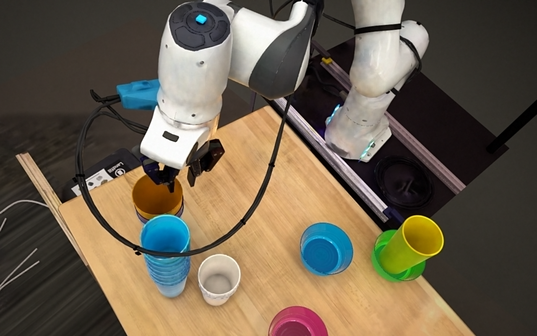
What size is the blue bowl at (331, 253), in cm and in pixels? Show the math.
True size: about 12.1 cm
Opposite edges: (326, 222), (326, 275)
Size in pixels = 275 - 222 = 53 px
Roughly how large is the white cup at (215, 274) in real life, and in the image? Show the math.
True size: about 7.9 cm
Opposite edges: (197, 274), (240, 274)
Size in pixels = 240 - 197 = 43 px
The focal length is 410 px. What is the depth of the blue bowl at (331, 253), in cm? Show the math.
Distance = focal length * true size / size in pixels = 410 * 12.1 / 53 = 93.6 cm
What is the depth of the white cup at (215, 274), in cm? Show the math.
Distance = focal length * true size / size in pixels = 410 * 7.9 / 43 = 75.3 cm
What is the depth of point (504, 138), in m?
1.26
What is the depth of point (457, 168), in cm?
127.3
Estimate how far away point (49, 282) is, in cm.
169.6
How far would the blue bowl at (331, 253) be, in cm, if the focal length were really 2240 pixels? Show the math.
Distance = focal length * true size / size in pixels = 2240 * 12.1 / 53 = 511.4 cm
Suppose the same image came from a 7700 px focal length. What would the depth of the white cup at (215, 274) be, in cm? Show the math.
Distance = focal length * true size / size in pixels = 7700 * 7.9 / 43 = 1414.7 cm
